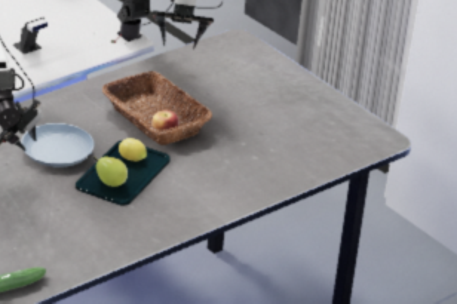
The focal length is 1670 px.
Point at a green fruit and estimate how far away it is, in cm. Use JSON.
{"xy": [109, 171], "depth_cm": 433.9}
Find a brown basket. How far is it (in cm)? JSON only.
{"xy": [156, 97], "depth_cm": 475.7}
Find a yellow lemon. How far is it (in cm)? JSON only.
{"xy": [128, 146], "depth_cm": 445.6}
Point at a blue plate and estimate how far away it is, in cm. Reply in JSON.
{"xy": [52, 143], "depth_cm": 454.5}
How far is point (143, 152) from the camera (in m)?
4.46
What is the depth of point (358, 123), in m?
4.71
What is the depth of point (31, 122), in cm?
425.0
